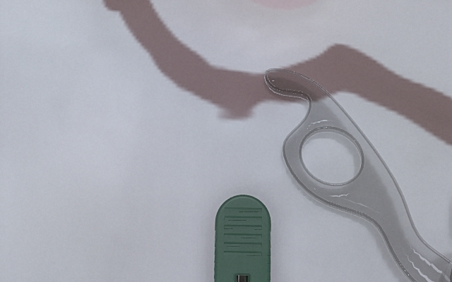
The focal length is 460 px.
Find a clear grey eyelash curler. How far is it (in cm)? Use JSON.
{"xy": [367, 202], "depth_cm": 10.5}
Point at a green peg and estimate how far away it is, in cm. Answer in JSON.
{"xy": [252, 229], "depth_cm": 8.7}
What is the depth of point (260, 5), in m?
0.138
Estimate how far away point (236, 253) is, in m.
0.086
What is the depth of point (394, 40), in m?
0.135
